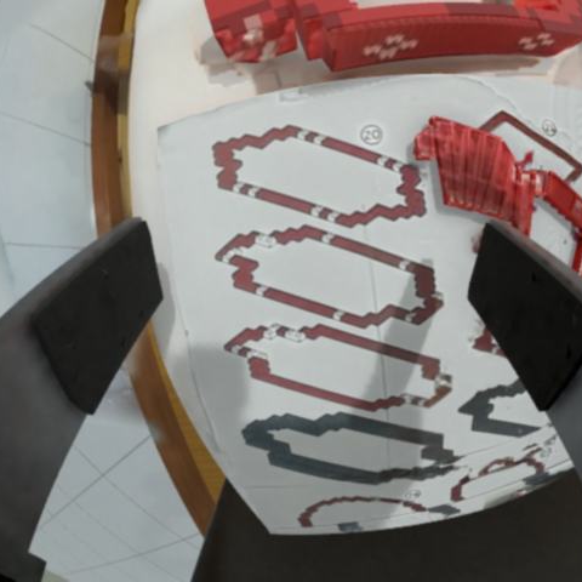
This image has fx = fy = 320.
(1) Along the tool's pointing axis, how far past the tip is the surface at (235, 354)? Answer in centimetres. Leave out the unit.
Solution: 1.4
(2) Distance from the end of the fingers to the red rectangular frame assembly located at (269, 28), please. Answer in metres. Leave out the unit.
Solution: 0.075
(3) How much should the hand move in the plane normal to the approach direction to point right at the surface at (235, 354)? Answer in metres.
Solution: left: 0.031, then down: 0.045
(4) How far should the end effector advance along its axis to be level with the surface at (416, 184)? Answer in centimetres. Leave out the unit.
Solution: 3.4
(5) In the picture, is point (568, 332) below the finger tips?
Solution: yes
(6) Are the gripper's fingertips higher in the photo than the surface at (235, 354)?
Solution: yes
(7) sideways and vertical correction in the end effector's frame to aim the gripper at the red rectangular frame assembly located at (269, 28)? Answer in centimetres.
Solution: left: 1.4, then up: 6.6
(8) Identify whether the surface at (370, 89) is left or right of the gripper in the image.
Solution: right
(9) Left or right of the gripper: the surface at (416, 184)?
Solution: right
